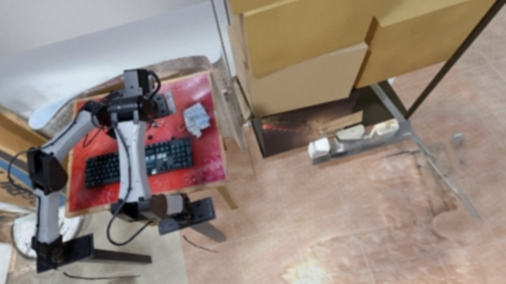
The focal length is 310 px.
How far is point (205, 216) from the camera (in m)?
1.081
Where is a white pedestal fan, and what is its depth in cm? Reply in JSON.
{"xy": [25, 228], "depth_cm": 198.8}
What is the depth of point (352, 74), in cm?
113.9
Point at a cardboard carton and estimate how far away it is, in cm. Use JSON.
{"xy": [264, 89], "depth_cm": 112.5}
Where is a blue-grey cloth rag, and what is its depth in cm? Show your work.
Location: (197, 117)
Endpoints: (186, 127), (206, 114)
Apparent size = √((206 - 186)² + (127 - 114)²) = 24 px
Actual size ≈ 10.2 cm
Distance from the camera = focal length · actual size / apparent size = 310 · 10.2 / 24 = 131.8 cm
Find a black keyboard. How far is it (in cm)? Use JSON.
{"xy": [175, 157], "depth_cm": 119.4}
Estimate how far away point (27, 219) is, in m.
2.014
